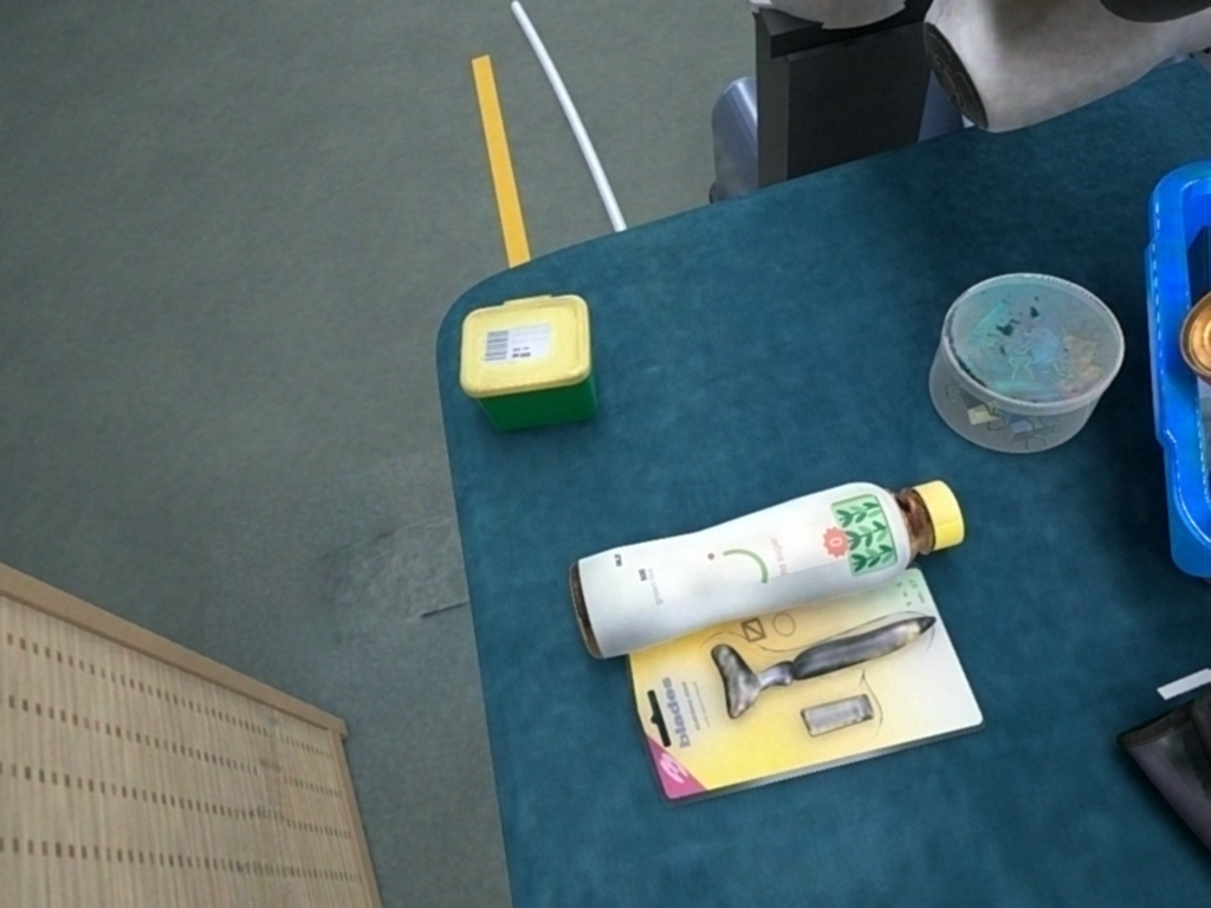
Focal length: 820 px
What width must the gripper clear to close on the white bottle seen at (731, 556)?
Answer: about 0.057m
What distance is there between the clear round tub seen at (944, 391) and the white bottle seen at (731, 556)?
Answer: about 0.191m
Actual length of the white bottle seen at (731, 556), please.
Answer: about 0.212m
